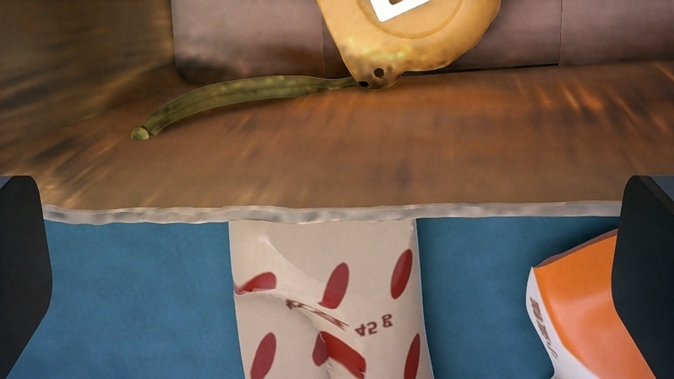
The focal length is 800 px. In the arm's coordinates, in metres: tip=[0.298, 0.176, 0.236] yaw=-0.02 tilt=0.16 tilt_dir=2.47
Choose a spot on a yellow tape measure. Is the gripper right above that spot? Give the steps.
Yellow tape measure: pixel (373, 53)
Going straight down, the gripper lands at: (394, 57)
Offset right in the picture ≈ -0.007 m
Offset up in the picture ≈ 0.001 m
Picture right, in the arm's axes = (cos(yaw), sin(yaw)) = (cos(-0.02), sin(-0.02)) = (1.000, -0.020)
Picture up, in the arm's axes = (-sin(yaw), cos(yaw)) = (0.020, 1.000)
Move = offset right × picture right + offset up × picture up = -0.007 × (1.000, -0.020) + 0.001 × (0.020, 1.000) = (-0.007, 0.001) m
Target = tip + move = (0.298, 0.176) + (-0.007, 0.001) = (0.291, 0.177) m
Distance to move = √((-0.007)² + 0.001²) = 0.007 m
Lined up (within 0.02 m)? 0.007 < 0.02, so yes
